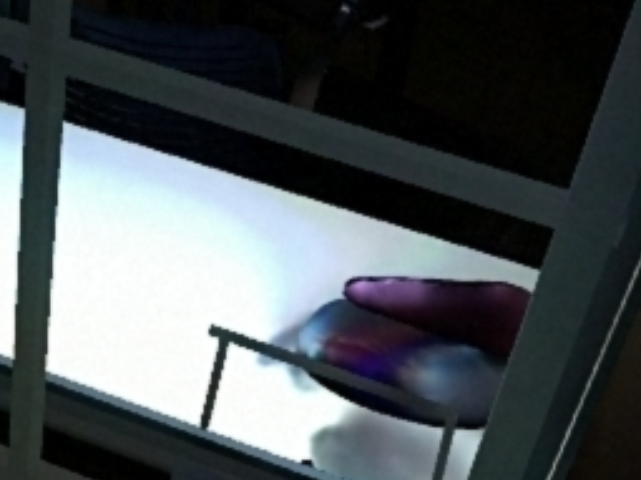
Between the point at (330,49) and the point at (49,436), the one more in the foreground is the point at (49,436).
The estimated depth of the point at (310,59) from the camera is 1.87 m.
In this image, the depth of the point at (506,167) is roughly 3.02 m.
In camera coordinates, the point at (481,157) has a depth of 3.05 m.
